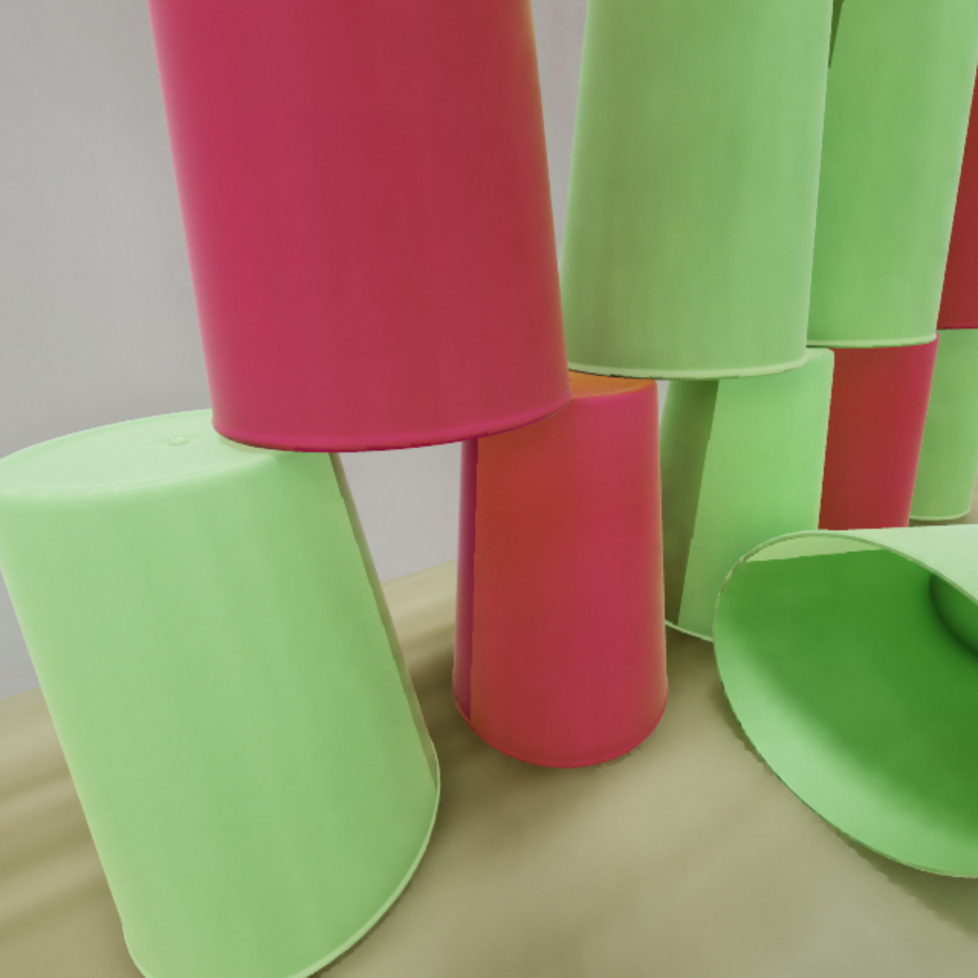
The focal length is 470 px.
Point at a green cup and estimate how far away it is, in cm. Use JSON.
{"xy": [847, 671], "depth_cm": 12.6}
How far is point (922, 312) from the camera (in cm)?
12.6
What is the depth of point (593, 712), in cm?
10.4
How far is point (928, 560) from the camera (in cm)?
7.6
